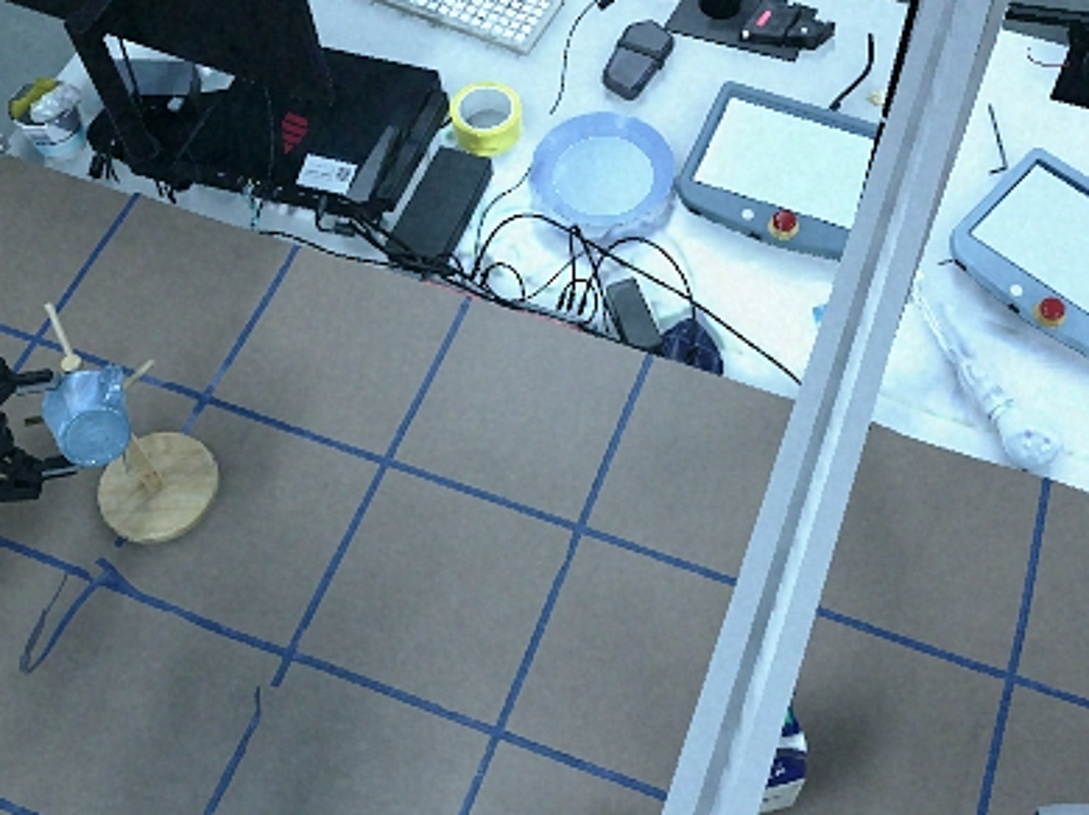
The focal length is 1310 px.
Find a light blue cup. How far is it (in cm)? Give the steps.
Location: (76, 428)
Endpoints: (78, 371), (93, 465)
Size in pixels = sqrt((93 - 78)^2 + (465 - 371)^2) = 95 px
True size ≈ 9.2 cm
Distance = focal length * true size / size in pixels = 1310 * 9.2 / 95 = 126.9 cm
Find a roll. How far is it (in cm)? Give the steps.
Location: (478, 96)
Endpoints: (453, 118), (521, 118)
Size in pixels = 521 - 453 = 68 px
True size ≈ 9.7 cm
Distance = focal length * true size / size in pixels = 1310 * 9.7 / 68 = 186.9 cm
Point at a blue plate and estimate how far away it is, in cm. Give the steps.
Location: (601, 160)
Endpoints: (531, 168), (675, 168)
Size in pixels = 675 - 531 = 144 px
True size ≈ 20.3 cm
Distance = focal length * true size / size in pixels = 1310 * 20.3 / 144 = 184.7 cm
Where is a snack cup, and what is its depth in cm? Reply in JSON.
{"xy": [40, 126], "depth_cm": 179.8}
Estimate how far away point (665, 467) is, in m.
1.517
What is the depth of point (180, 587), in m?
1.445
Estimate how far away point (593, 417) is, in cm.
155.3
